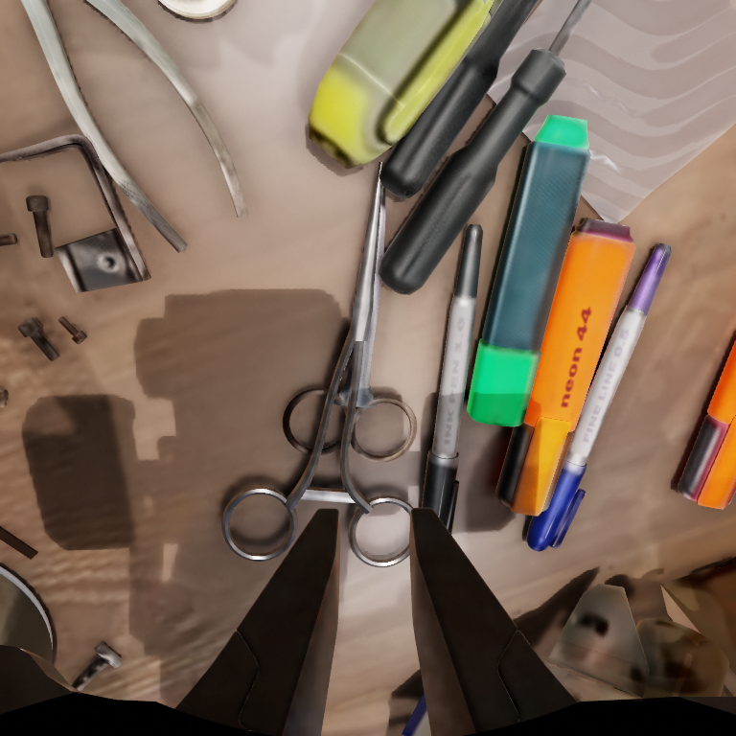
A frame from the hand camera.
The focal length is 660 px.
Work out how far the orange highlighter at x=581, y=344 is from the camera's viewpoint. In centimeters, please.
25.4 cm
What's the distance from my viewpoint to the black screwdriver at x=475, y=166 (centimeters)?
22.2 cm
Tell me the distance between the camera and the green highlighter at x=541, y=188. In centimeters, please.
23.1 cm
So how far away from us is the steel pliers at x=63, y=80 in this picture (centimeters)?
20.8 cm
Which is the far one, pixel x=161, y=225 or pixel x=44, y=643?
Pixel x=44, y=643
